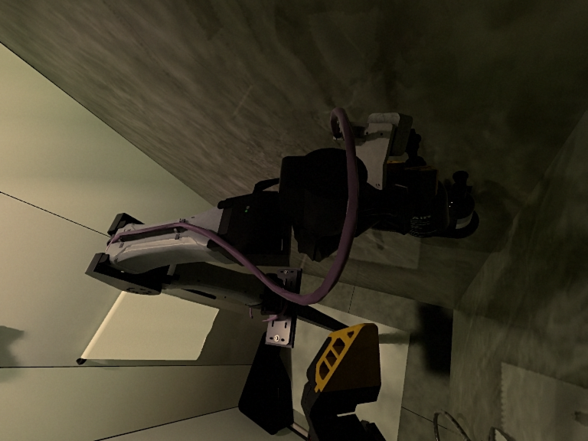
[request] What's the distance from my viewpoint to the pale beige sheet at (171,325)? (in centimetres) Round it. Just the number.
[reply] 101
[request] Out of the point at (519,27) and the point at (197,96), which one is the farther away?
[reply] point at (197,96)
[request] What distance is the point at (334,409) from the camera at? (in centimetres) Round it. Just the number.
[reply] 18
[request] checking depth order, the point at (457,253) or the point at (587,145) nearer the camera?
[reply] point at (587,145)
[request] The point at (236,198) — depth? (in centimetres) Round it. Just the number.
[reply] 26
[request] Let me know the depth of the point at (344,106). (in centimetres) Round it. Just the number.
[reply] 42
